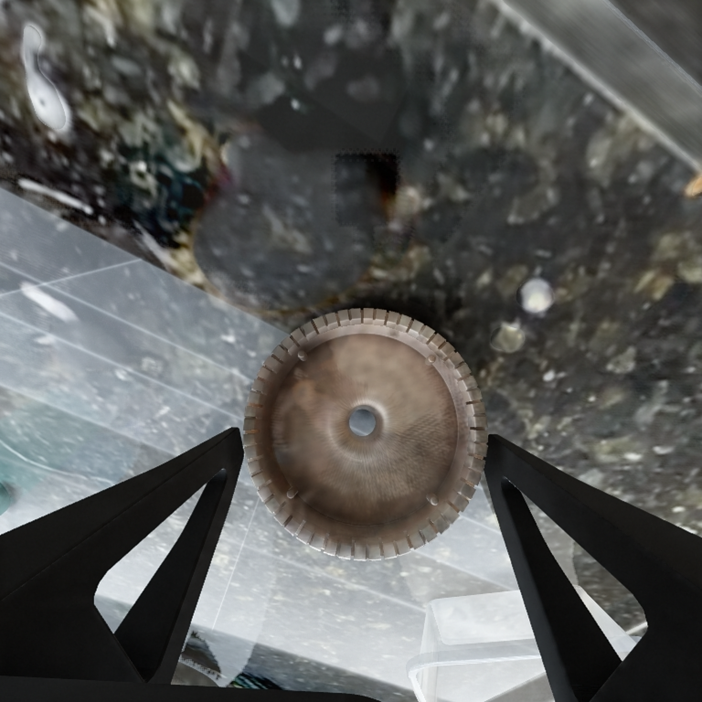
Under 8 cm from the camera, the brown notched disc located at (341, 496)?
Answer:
nope
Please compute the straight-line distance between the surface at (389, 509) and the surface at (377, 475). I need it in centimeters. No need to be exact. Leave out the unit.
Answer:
1
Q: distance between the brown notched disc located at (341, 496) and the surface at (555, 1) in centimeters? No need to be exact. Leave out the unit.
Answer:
14
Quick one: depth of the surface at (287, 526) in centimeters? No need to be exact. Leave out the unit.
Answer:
9
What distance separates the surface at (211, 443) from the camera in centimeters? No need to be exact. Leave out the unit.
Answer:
9
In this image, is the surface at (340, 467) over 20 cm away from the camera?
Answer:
nope
